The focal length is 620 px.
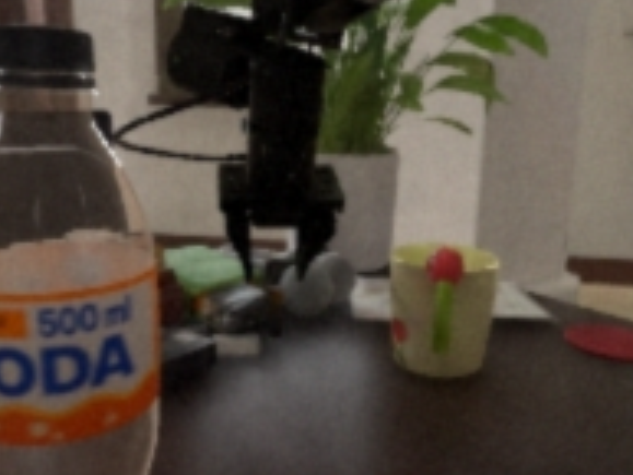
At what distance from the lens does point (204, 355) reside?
1.682ft

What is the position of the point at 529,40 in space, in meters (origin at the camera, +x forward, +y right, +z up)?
(0.893, 0.298, 0.284)

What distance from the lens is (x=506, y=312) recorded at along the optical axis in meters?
0.654

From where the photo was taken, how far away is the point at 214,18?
1.570 ft

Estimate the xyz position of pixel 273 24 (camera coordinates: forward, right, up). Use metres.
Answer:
(0.429, -0.032, 0.149)

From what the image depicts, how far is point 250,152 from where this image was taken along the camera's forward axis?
0.493 m

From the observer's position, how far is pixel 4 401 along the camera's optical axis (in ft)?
0.555

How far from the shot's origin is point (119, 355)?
180 millimetres

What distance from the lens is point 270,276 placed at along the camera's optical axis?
63.6 cm

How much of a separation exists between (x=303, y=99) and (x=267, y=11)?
0.067 metres

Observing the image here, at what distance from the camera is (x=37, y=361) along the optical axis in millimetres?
167
